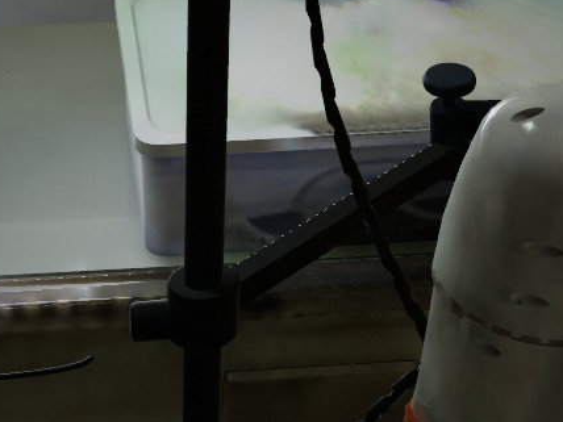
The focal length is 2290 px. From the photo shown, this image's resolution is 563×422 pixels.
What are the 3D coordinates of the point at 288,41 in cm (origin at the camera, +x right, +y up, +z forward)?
(0.7, 17.0, 229.1)

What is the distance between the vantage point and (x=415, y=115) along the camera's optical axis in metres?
2.191

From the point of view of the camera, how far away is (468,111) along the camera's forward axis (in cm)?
176.9

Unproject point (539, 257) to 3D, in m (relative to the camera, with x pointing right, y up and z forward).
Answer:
(0.125, -0.022, 1.100)

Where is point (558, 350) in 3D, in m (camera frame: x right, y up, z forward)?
(0.136, -0.069, 1.124)

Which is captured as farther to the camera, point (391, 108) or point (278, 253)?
point (391, 108)

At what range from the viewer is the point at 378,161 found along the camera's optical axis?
2.183 metres

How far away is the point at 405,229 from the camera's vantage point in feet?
7.319

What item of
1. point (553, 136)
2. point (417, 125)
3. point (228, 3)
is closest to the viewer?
point (553, 136)

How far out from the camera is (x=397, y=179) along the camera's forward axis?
1727 millimetres

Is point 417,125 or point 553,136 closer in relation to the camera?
point 553,136

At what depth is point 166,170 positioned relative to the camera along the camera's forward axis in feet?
7.078

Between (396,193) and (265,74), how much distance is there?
0.543 m

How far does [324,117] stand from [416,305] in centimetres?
88.5

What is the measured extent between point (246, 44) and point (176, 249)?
8.97 inches

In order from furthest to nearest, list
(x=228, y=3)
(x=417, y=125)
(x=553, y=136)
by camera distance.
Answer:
(x=417, y=125)
(x=228, y=3)
(x=553, y=136)

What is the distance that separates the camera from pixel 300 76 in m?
2.240

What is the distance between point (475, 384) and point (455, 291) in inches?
1.97

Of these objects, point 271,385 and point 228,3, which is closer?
point 228,3

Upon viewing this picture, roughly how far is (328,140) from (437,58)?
183mm

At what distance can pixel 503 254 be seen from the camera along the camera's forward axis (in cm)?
110.7

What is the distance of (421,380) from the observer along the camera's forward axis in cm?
119.6

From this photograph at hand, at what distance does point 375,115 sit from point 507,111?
1078 mm
